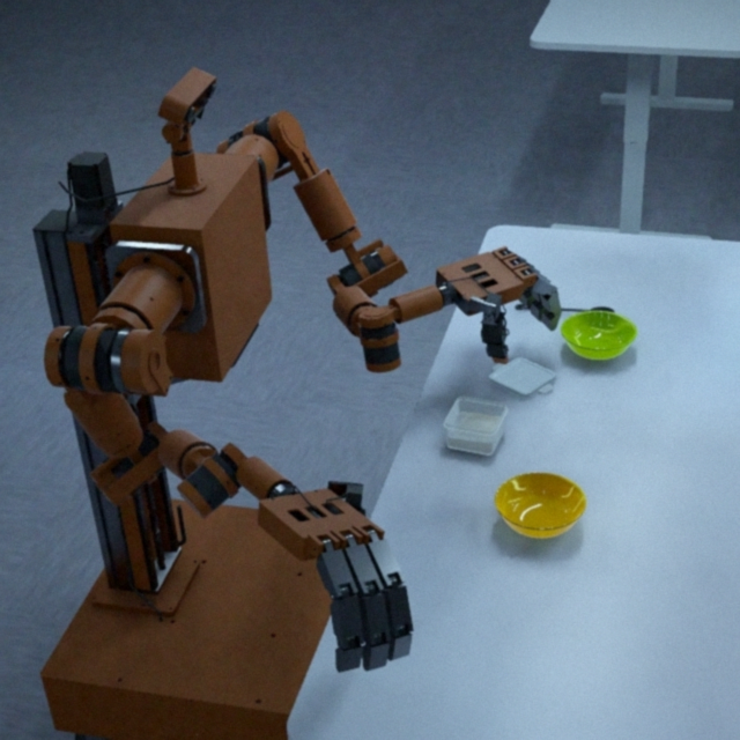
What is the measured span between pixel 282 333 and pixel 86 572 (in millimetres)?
1214

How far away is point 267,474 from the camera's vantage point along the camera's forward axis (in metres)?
1.894

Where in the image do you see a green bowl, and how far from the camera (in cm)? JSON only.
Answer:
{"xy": [599, 343], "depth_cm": 262.0}

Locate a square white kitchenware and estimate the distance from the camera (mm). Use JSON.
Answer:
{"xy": [507, 378], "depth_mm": 2521}

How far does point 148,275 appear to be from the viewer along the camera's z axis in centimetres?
204.9

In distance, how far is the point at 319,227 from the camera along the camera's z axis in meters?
2.578

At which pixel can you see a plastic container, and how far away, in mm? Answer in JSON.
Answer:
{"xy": [464, 435], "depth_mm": 2320}

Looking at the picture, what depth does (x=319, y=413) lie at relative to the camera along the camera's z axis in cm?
382.5

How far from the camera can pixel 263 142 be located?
8.219ft

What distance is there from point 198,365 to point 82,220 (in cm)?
33.1

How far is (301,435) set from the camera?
3.736 metres

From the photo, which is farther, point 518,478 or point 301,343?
point 301,343

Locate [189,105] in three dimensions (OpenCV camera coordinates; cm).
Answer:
(-28.7, -41.9, 205.5)

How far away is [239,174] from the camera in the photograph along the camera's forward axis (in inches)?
88.66

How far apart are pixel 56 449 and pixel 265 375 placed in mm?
678

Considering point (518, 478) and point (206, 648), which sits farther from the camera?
point (206, 648)

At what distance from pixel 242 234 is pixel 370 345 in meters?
0.304

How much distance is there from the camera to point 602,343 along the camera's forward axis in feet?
8.594

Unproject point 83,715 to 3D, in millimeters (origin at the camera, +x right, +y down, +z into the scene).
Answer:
(-574, 693, 2597)

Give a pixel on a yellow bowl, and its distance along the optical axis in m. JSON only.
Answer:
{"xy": [535, 495], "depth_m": 2.207}

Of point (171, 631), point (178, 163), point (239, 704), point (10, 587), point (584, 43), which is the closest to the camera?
point (178, 163)
